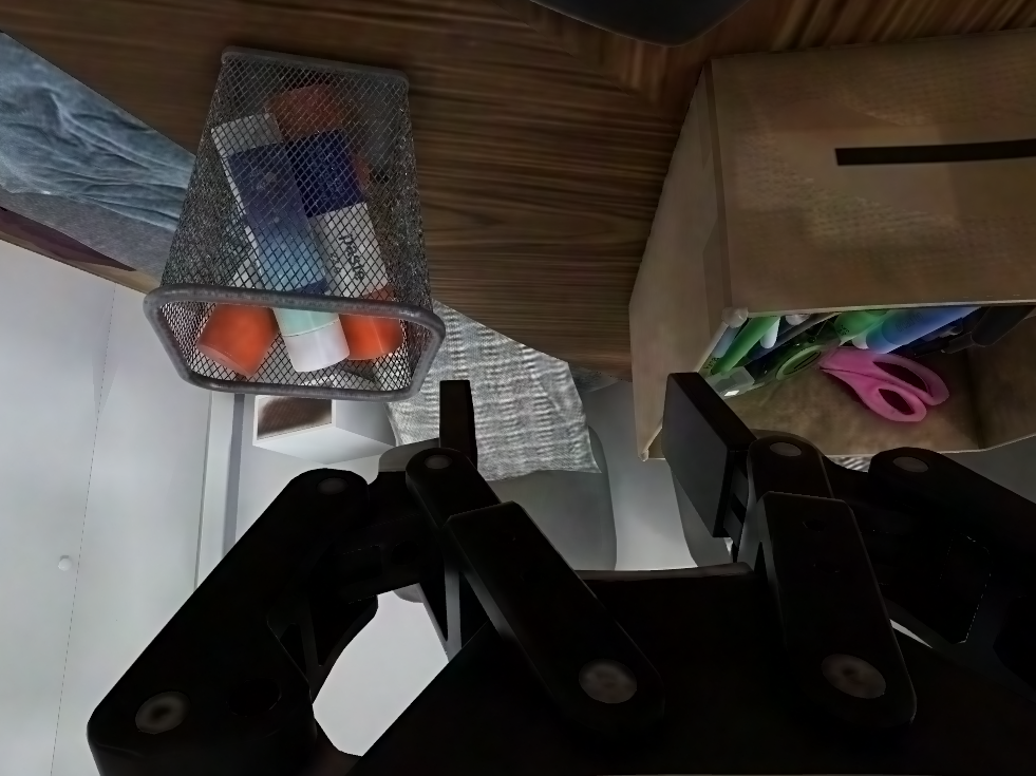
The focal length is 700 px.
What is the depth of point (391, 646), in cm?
195.1
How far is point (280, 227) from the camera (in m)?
0.258
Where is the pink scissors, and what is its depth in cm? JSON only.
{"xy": [849, 366], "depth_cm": 42.7}
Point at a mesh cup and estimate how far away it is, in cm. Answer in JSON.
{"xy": [380, 118], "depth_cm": 29.2}
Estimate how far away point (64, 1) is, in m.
0.240
